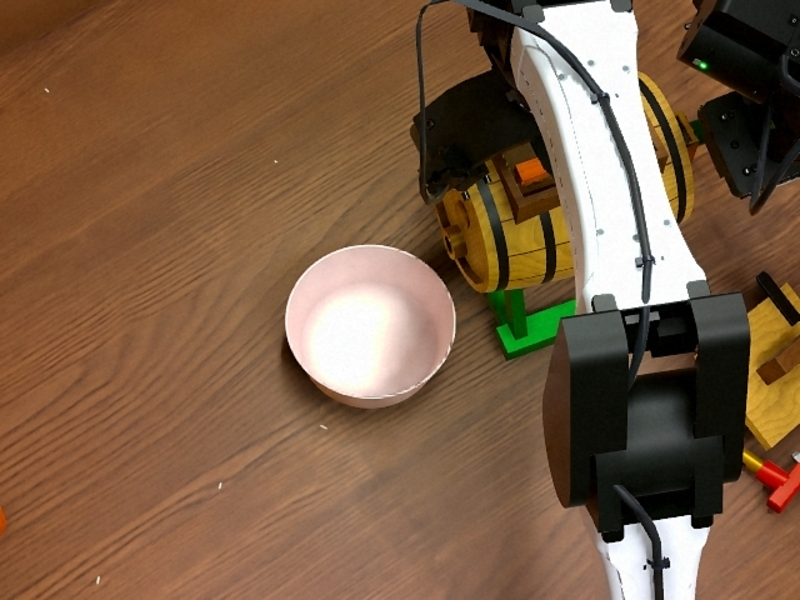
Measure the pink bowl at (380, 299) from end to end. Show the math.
Real span ≈ 11.6 cm
Opposite edges: (311, 265), (427, 380)
Apparent span = √((427 - 311)² + (380 - 265)²) = 163 px
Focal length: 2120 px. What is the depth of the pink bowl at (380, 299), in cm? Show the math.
Depth = focal length × real span / apparent span = 2120 × 11.6 / 163 = 150.9 cm
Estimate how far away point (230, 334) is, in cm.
152.3
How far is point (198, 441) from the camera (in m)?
1.486
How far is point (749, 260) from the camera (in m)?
1.565
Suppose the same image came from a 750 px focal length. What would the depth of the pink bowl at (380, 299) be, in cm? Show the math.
Depth = focal length × real span / apparent span = 750 × 11.6 / 163 = 53.4 cm
